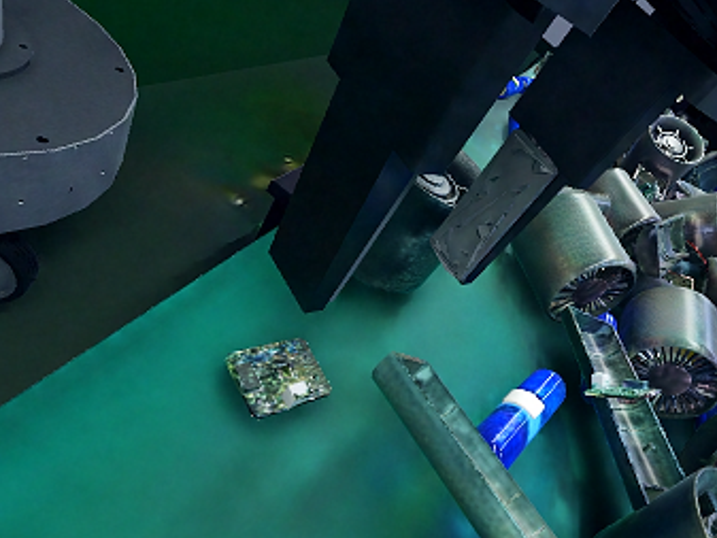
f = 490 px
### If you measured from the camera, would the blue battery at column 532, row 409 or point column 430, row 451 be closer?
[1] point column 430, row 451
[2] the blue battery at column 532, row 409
[1]

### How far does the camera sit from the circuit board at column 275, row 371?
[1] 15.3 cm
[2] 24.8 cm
[1]

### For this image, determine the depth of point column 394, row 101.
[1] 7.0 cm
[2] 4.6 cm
[1]

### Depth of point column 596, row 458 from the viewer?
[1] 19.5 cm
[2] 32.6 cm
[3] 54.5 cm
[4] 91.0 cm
[1]

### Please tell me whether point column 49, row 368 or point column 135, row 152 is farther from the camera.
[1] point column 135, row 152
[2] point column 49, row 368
[1]

